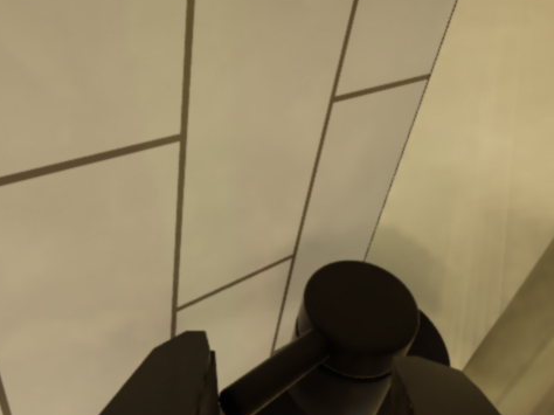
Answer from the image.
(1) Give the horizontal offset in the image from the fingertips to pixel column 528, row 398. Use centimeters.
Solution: right: 7 cm
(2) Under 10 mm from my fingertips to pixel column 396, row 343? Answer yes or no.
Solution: no
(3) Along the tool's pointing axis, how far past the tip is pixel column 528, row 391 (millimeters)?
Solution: 51 mm
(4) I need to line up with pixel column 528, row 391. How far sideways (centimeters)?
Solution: right: 7 cm
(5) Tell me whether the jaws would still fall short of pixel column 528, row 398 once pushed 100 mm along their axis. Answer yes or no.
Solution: no
